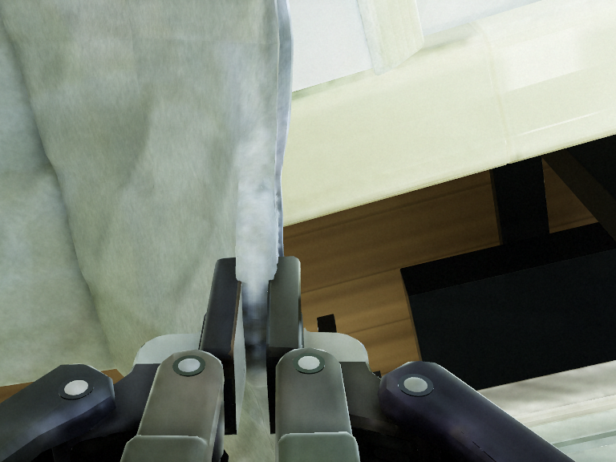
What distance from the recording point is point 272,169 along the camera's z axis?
166 millimetres

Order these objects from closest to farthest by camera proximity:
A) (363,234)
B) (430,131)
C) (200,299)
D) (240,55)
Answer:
(240,55), (200,299), (430,131), (363,234)

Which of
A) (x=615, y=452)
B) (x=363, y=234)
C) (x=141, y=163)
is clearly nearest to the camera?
(x=141, y=163)

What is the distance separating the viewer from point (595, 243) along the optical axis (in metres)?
1.197

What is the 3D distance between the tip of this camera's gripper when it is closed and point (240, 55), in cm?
5.8

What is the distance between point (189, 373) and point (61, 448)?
25 millimetres

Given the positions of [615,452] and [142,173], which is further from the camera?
[615,452]

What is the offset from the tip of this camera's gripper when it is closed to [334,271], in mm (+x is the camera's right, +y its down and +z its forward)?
(62, 63, 1258)

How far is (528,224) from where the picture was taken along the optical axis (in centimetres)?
124.8

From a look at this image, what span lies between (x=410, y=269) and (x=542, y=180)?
260 millimetres

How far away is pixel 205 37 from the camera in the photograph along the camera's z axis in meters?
0.191

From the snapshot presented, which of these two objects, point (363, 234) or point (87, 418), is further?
point (363, 234)

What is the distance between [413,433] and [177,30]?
0.132 meters

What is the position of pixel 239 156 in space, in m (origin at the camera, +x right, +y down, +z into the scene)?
(-0.016, -0.017, 0.170)

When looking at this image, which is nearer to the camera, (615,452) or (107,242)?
(107,242)

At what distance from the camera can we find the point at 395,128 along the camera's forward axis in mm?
312

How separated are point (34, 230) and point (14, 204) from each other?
0.014m

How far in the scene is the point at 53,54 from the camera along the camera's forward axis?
26.7 cm

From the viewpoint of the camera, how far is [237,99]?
0.177 m

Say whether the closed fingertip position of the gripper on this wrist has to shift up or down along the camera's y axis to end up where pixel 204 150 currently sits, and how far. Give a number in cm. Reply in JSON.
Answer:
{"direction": "up", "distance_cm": 3.8}

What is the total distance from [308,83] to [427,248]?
1.139 m

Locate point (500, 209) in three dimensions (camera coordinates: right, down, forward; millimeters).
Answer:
(319, -35, 1232)

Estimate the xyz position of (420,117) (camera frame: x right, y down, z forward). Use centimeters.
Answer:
(4.7, -4.8, 31.1)

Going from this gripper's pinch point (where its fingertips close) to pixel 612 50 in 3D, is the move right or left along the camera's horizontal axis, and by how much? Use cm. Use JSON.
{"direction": "right", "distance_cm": 13.5}

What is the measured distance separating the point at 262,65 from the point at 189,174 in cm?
5.8

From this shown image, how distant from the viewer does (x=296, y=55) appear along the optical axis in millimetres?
302

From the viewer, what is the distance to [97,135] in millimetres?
264
